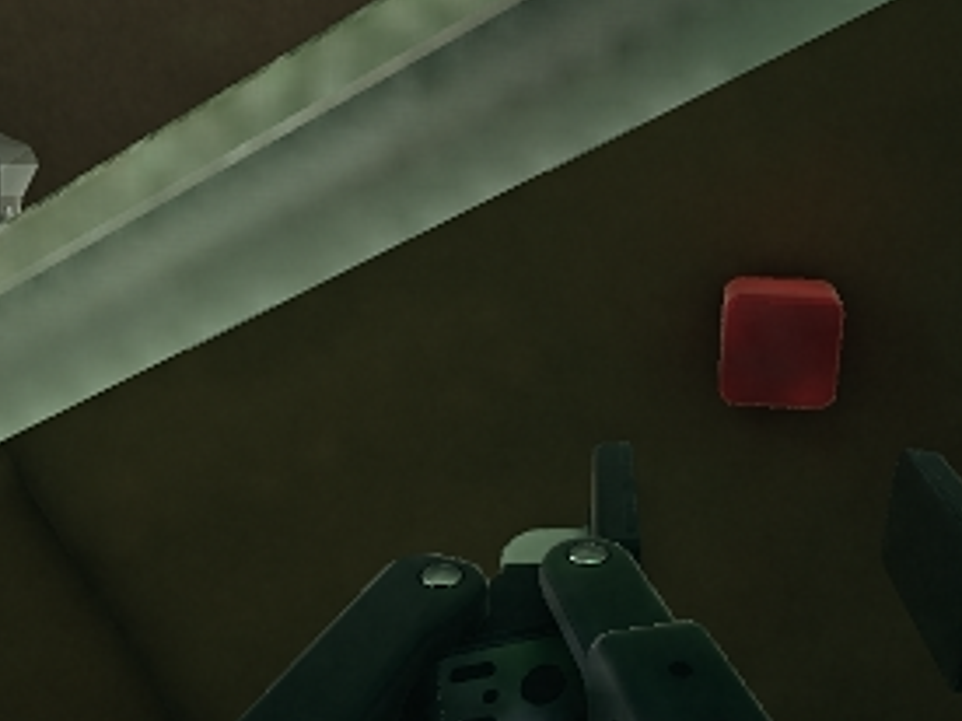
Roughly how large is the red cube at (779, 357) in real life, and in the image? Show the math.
Real span ≈ 2.9 cm
Edges: (777, 405), (784, 280)
Span in the image = √((784 - 777)² + (405 - 280)²) = 125 px
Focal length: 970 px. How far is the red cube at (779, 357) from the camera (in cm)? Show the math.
Distance from the camera = focal length × real span / span in the image = 970 × 2.9 / 125 = 22.5 cm
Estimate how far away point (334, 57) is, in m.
0.11
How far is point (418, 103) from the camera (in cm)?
11.6
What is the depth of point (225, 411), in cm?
28.1
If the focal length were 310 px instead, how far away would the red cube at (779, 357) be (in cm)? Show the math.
Distance from the camera = focal length × real span / span in the image = 310 × 2.9 / 125 = 7.2 cm
